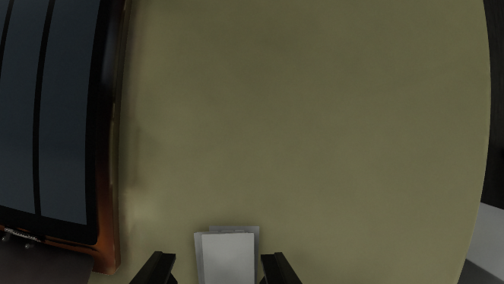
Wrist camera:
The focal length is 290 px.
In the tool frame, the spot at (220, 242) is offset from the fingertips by 0.0 centimetres right, 0.5 centimetres up and 3.0 centimetres forward.
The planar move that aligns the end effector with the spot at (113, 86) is 6.9 centimetres left and 10.6 centimetres up.
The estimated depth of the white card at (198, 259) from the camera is 18.2 centimetres.
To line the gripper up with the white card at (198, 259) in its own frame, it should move 1.5 centimetres left and 1.1 centimetres down.
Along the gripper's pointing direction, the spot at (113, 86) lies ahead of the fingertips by 2.8 centimetres.
